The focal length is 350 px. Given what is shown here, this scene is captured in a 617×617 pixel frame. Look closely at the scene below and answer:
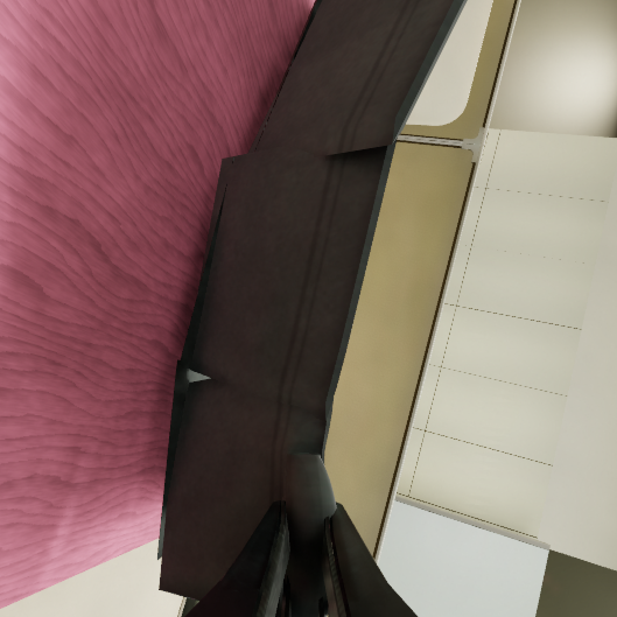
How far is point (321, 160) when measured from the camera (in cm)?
12.3

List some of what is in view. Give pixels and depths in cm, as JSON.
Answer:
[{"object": "folded dark garment", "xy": [383, 27], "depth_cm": 12.7}]

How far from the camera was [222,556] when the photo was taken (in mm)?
99

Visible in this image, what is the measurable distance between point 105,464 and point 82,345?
0.053 metres

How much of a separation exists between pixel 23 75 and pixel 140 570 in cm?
42.8

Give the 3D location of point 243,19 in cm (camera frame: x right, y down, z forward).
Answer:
(-3.0, -11.9, 19.1)

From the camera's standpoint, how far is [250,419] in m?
0.115

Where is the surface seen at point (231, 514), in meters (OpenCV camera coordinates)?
(-0.026, 0.071, 0.103)

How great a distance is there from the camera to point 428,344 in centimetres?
72.2

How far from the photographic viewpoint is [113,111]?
0.415ft

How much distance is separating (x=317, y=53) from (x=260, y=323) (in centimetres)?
9.9

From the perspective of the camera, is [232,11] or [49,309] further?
[232,11]

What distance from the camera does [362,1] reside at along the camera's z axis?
0.473 ft

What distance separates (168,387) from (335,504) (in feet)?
0.376

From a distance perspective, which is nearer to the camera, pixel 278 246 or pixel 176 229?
pixel 278 246

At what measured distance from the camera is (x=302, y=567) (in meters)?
0.069

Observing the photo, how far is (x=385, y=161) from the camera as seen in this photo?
0.357 ft

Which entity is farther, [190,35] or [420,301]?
[420,301]
